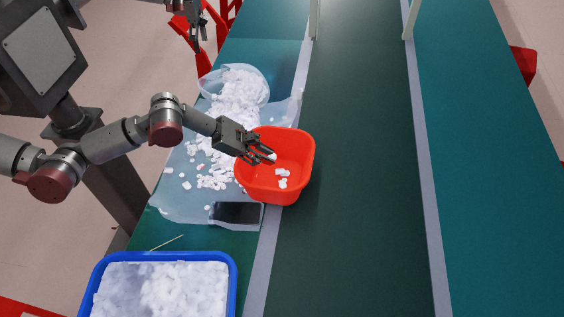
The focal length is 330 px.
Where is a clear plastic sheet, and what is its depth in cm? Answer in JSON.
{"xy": [178, 198], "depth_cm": 107.2}
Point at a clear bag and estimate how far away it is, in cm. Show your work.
Pixel: (256, 82)
Edges: (198, 86), (268, 86)
Apparent size = 268 - 198 = 70 px
Actual size ≈ 28.9 cm
Distance from the camera = focal length · actual size / apparent size = 330 · 28.9 / 70 = 136.2 cm
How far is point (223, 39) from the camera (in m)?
2.28
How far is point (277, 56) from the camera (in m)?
1.53
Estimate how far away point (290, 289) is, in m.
0.88
